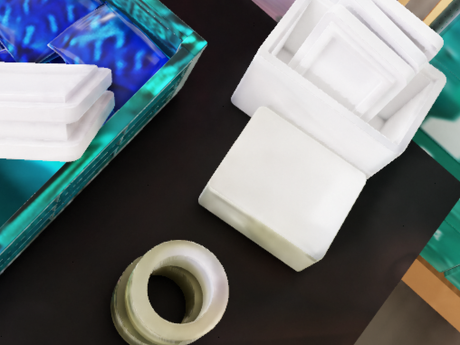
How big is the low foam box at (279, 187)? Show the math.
Real size ≈ 17.0 cm
Opposite edges: (228, 152), (339, 228)
Size in pixels = √((339 − 228)² + (228 − 152)²) = 135 px
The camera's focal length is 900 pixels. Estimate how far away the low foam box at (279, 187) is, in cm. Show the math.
Depth = focal length × real size ÷ size in pixels = 900 × 17.0 ÷ 135 = 113.3 cm
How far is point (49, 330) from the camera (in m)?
1.10
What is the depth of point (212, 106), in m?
1.27
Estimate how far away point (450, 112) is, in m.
1.55
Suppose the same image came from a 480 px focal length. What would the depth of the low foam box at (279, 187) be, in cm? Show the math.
Depth = focal length × real size ÷ size in pixels = 480 × 17.0 ÷ 135 = 60.4 cm
